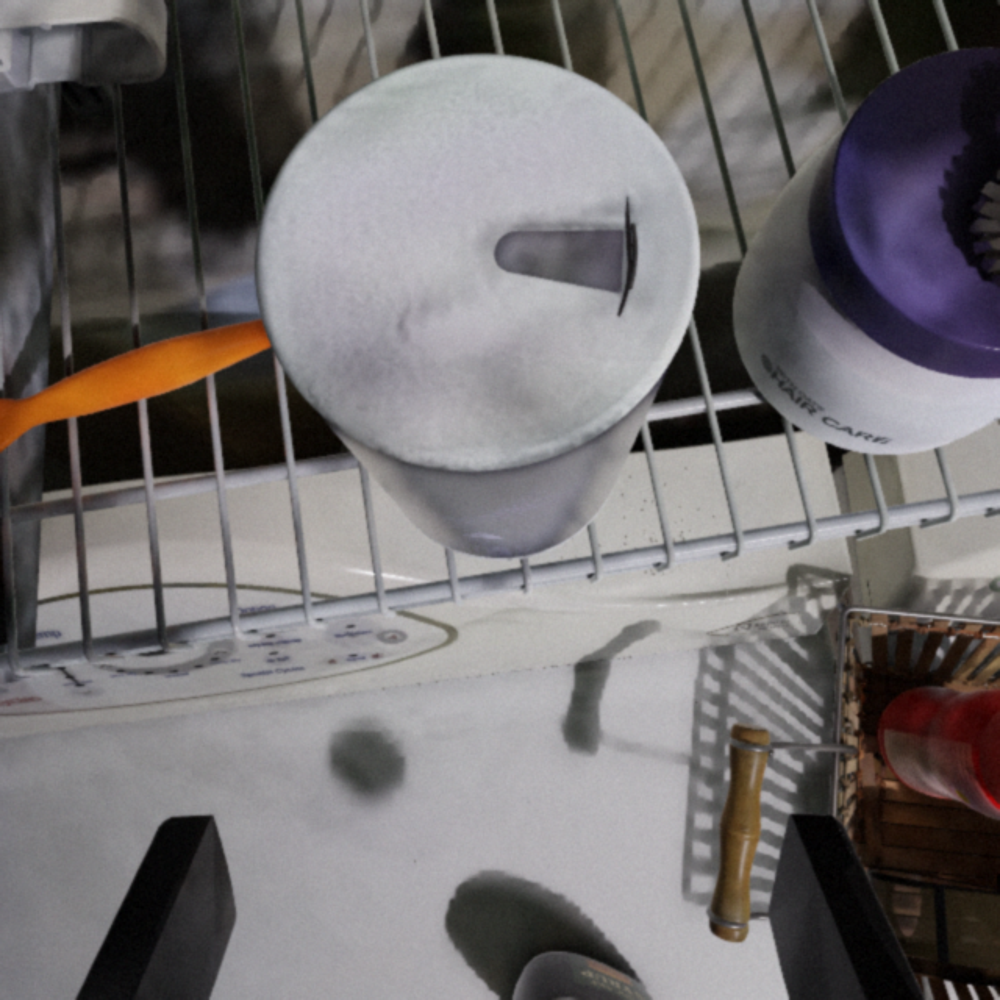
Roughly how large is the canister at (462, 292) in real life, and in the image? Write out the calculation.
Physical size ≈ 8.9 cm
Opposite edges: (376, 479), (566, 69)
Size in the image = √((566 - 376)² + (479 - 69)²) = 452 px
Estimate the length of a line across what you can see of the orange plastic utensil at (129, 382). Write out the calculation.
Physical size ≈ 1.7 cm
Opposite edges: (119, 355), (136, 401)
Size in the image = √((136 - 119)² + (401 - 355)²) = 49 px
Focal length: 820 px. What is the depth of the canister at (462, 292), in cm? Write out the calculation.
Depth = focal length · physical size / size in the image = 820 · 8.9 / 452 = 16.1 cm
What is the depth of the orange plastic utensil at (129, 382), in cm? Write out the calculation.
Depth = focal length · physical size / size in the image = 820 · 1.7 / 49 = 28.4 cm
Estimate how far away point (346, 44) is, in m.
0.46
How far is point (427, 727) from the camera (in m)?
0.57
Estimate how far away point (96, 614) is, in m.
0.46
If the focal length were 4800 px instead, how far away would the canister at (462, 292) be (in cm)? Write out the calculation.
Depth = focal length · physical size / size in the image = 4800 · 8.9 / 452 = 94.5 cm
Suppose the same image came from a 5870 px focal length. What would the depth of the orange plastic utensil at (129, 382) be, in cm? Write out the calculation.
Depth = focal length · physical size / size in the image = 5870 · 1.7 / 49 = 203.7 cm
